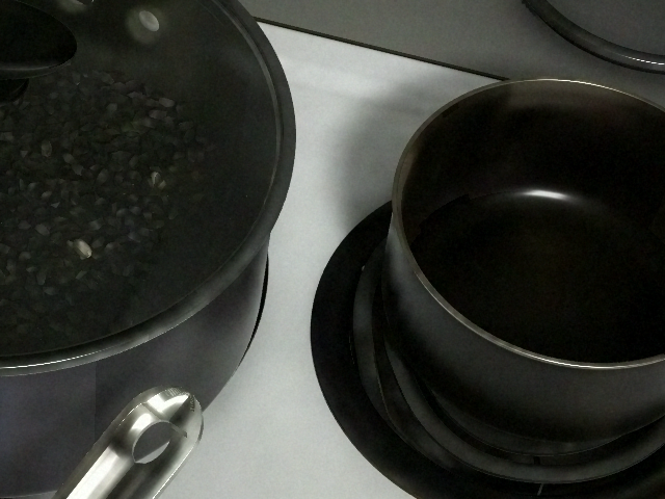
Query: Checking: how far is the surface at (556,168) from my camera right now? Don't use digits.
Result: Eight hundred ninety-four millimetres.
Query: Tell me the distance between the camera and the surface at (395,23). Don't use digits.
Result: Nine hundred seventy-five millimetres.
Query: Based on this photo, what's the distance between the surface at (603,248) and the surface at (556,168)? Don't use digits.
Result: Forty-one millimetres.
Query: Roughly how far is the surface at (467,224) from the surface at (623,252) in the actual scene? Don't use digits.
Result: Seventy-one millimetres.
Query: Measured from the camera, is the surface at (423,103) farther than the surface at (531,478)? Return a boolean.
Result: True
